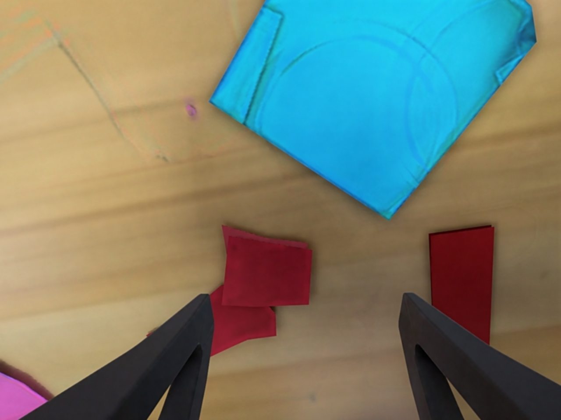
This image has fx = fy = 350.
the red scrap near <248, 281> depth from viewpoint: 16.5 cm.
